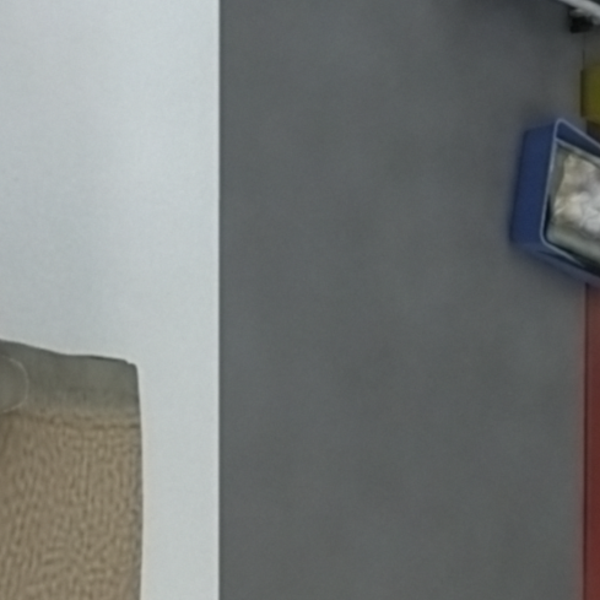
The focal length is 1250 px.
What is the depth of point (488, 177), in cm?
198.4
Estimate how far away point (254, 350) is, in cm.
159.2
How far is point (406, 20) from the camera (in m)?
1.833
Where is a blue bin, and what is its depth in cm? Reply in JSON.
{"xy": [594, 198], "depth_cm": 205.5}
